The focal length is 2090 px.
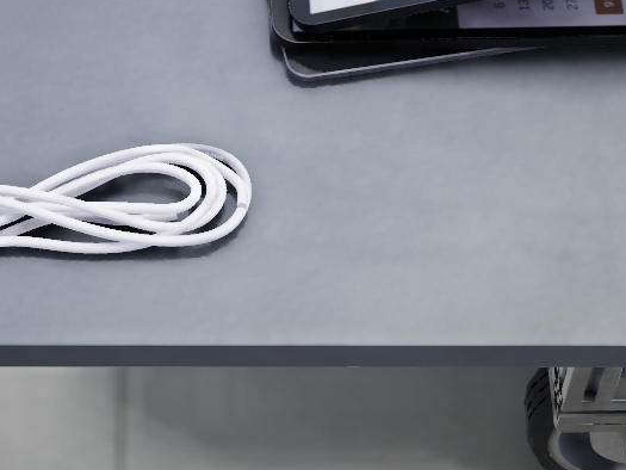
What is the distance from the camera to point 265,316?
2.718 ft

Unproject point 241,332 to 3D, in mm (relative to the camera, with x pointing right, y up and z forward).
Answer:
(-28, -38, 824)

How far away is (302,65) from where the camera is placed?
2.915 ft

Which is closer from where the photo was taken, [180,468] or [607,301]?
[607,301]

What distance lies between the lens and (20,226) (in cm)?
84.1

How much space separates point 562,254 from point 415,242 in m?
0.060

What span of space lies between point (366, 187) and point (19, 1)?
177 mm

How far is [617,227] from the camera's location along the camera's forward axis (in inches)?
33.80

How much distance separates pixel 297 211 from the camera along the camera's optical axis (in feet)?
2.809

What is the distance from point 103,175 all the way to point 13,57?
0.081 meters

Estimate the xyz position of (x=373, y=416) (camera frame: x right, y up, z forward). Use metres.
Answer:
(0.048, -0.143, 1.647)

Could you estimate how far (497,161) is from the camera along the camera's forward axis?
874mm

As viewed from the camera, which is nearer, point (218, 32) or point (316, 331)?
point (316, 331)

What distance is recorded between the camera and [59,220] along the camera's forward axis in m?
0.831

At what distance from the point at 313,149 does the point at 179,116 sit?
0.192ft

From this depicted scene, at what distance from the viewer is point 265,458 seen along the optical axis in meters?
1.623
